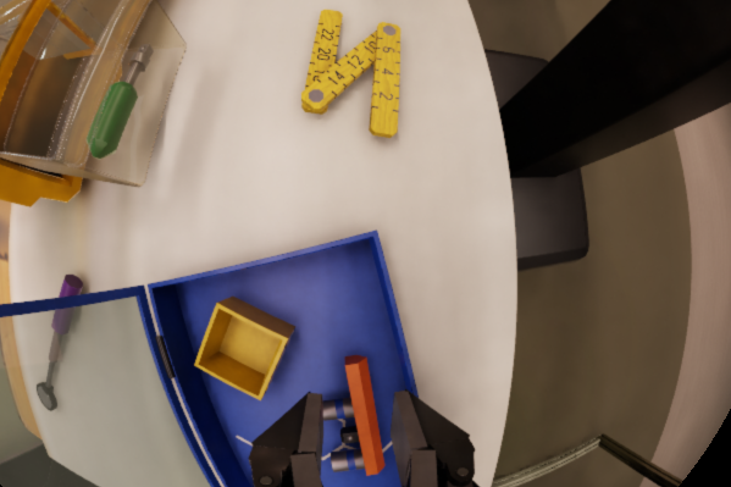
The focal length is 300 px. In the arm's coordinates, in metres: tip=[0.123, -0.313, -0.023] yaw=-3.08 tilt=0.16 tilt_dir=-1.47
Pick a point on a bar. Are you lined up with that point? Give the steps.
Bar: at (364, 418)
Going straight down, the gripper lands at: (353, 374)
Error right in the picture ≈ 0.007 m
Error up in the picture ≈ -0.033 m
Picture right, in the arm's axes = (cos(yaw), sin(yaw)) = (cos(-3.08), sin(-3.08)) = (-0.998, -0.062)
Picture up, in the arm's axes = (-sin(yaw), cos(yaw)) = (0.062, -0.998)
Move = error right × picture right + error up × picture up = 0.007 × (-0.998, -0.062) + (-0.033) × (0.062, -0.998) = (-0.009, 0.033) m
Goal = tip + move = (0.123, -0.313) + (-0.009, 0.033) = (0.114, -0.280) m
Distance to move = √((-0.009)² + 0.033²) = 0.034 m
Lined up (within 0.02 m)? 0.034 ≥ 0.02, so no
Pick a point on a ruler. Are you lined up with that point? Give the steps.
Ruler: at (385, 121)
Going straight down, the gripper lands at: (353, 374)
Error right in the picture ≈ 0.020 m
Error up in the picture ≈ 0.158 m
Picture right, in the arm's axes = (cos(yaw), sin(yaw)) = (cos(-3.08), sin(-3.08)) = (-0.998, -0.062)
Picture up, in the arm's axes = (-sin(yaw), cos(yaw)) = (0.062, -0.998)
Move = error right × picture right + error up × picture up = 0.020 × (-0.998, -0.062) + 0.158 × (0.062, -0.998) = (-0.010, -0.159) m
Goal = tip + move = (0.123, -0.313) + (-0.010, -0.159) = (0.113, -0.472) m
Distance to move = √((-0.010)² + (-0.159)²) = 0.159 m
Lined up (within 0.02 m)? 0.159 ≥ 0.02, so no
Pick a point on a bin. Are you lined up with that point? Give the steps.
Bin: at (237, 331)
Going straight down, the gripper lands at: (353, 374)
Error right in the picture ≈ -0.076 m
Error up in the picture ≈ 0.021 m
Picture right, in the arm's axes = (cos(yaw), sin(yaw)) = (cos(-3.08), sin(-3.08)) = (-0.998, -0.062)
Picture up, in the arm's axes = (-sin(yaw), cos(yaw)) = (0.062, -0.998)
Move = error right × picture right + error up × picture up = -0.076 × (-0.998, -0.062) + 0.021 × (0.062, -0.998) = (0.077, -0.016) m
Goal = tip + move = (0.123, -0.313) + (0.077, -0.016) = (0.200, -0.329) m
Distance to move = √(0.077² + (-0.016)²) = 0.079 m
Lined up (within 0.02 m)? 0.079 ≥ 0.02, so no
